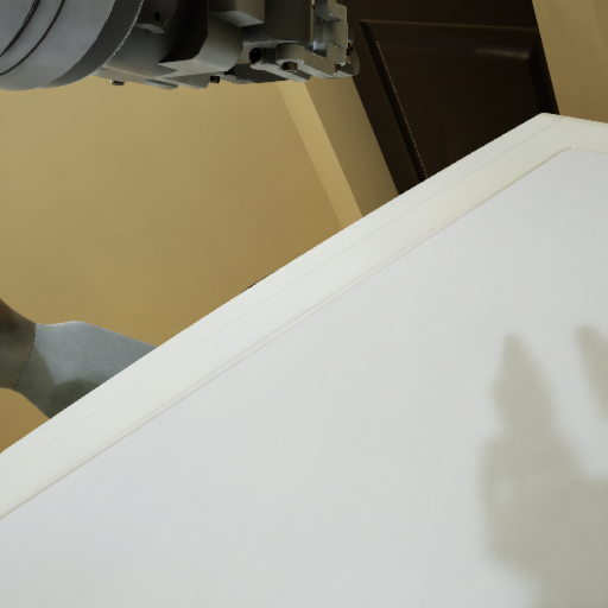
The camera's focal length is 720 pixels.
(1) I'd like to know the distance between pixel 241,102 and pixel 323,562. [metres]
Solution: 1.530 metres.
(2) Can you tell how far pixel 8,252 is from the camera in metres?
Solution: 1.650 metres.
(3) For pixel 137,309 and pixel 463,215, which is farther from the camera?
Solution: Pixel 137,309.
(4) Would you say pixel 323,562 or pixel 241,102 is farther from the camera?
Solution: Pixel 241,102.
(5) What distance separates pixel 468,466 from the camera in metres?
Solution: 0.334 metres.
